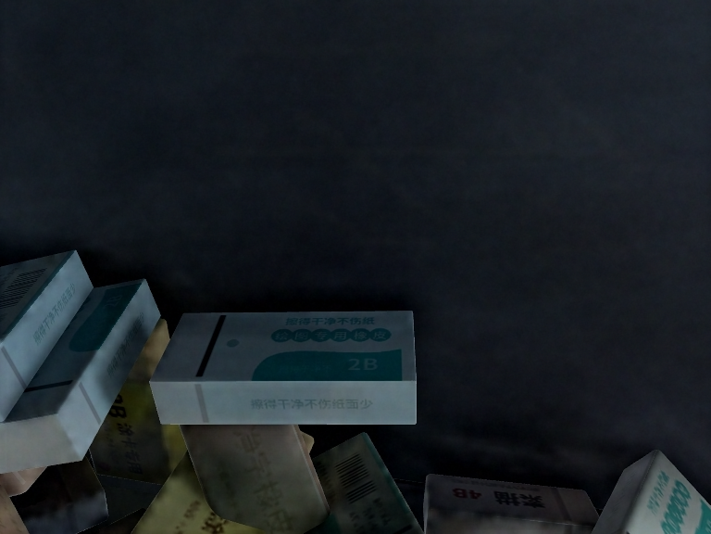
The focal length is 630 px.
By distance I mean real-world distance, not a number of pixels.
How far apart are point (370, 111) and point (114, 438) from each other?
0.395 ft

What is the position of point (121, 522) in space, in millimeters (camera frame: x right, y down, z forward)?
(-64, 70, 171)

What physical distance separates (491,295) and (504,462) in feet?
0.179

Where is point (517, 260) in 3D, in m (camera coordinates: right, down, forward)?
(0.037, -0.002, 0.142)

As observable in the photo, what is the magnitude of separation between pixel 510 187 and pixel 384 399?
0.052 metres

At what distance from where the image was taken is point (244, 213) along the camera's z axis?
15.2cm

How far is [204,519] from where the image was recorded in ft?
0.452

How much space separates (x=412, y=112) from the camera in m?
0.130

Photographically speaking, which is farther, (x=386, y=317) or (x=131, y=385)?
(x=131, y=385)

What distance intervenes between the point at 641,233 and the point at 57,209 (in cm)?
14.2

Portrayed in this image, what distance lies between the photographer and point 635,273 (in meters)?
0.137

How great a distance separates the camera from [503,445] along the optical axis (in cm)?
17.1

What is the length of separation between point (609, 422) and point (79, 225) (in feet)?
0.479

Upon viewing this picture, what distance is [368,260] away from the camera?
5.94 inches

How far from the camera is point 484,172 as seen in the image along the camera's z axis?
0.438ft

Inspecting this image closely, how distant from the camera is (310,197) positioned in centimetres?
14.6

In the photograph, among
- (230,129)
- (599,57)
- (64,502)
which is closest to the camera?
(599,57)

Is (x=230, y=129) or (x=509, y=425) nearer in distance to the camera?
(x=230, y=129)

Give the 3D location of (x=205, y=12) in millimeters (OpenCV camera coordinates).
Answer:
(-31, -52, 130)

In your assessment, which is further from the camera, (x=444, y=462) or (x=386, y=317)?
(x=444, y=462)

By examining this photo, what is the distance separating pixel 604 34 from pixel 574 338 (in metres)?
0.069

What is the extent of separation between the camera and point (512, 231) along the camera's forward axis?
0.139m

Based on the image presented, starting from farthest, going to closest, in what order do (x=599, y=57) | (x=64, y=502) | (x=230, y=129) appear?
(x=64, y=502)
(x=230, y=129)
(x=599, y=57)
